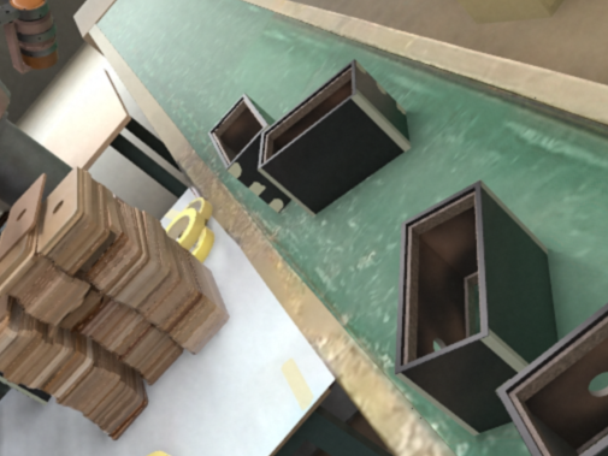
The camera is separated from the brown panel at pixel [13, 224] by 1.33 meters.
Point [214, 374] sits 1.28 meters from the camera.
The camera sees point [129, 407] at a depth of 1.37 meters.
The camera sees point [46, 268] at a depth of 1.24 meters.
